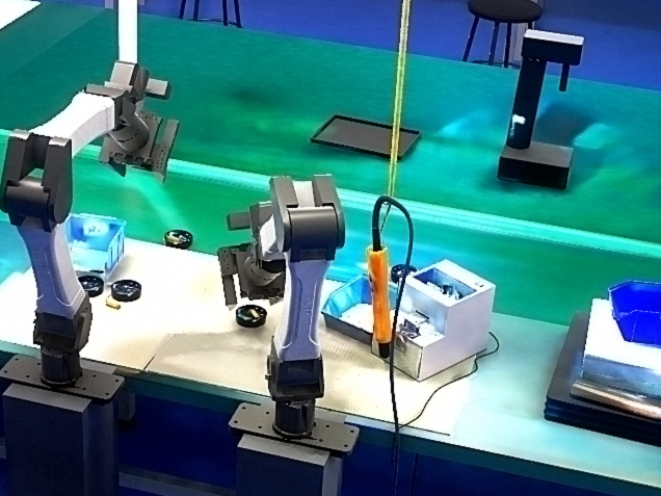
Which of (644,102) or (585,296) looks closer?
(585,296)

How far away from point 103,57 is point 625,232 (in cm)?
150.4

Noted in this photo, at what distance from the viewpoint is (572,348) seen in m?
2.287

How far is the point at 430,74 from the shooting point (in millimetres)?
3568

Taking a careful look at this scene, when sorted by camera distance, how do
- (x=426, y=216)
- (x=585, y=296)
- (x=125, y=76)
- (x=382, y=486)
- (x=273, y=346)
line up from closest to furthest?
1. (x=273, y=346)
2. (x=125, y=76)
3. (x=585, y=296)
4. (x=426, y=216)
5. (x=382, y=486)

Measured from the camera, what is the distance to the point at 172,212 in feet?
9.021

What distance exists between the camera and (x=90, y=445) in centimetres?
217.0

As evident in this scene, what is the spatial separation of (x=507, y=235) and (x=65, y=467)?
3.497ft

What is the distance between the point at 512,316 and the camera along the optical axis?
2.458 m

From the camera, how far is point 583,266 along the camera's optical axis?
265.4cm

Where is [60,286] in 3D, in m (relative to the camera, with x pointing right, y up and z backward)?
(-0.419, -0.060, -2.051)

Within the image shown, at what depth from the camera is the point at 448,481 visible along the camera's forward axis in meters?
3.201

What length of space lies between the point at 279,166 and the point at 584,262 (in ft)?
2.399

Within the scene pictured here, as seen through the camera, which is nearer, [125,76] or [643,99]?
[125,76]

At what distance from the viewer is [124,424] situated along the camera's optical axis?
3.300 meters

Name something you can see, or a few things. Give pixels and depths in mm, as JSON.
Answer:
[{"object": "blue bin", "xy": [643, 317], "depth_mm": 2195}]

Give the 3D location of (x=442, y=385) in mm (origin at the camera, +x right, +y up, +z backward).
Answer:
(188, -231, -2236)

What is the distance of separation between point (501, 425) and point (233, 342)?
0.491 metres
